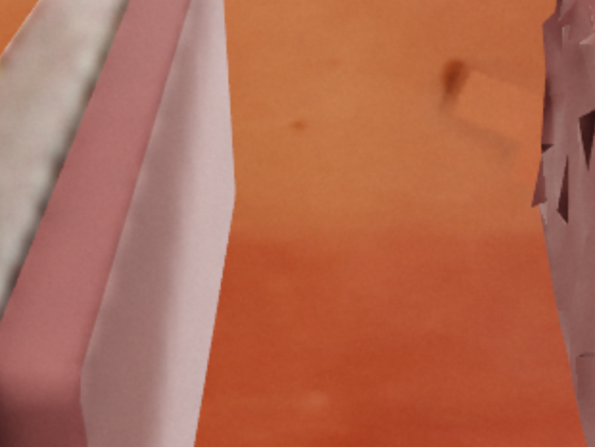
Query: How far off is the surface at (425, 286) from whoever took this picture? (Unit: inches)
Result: 8.6
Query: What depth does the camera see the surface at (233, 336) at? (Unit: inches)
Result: 8.7
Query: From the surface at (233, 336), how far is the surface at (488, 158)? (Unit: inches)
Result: 2.3
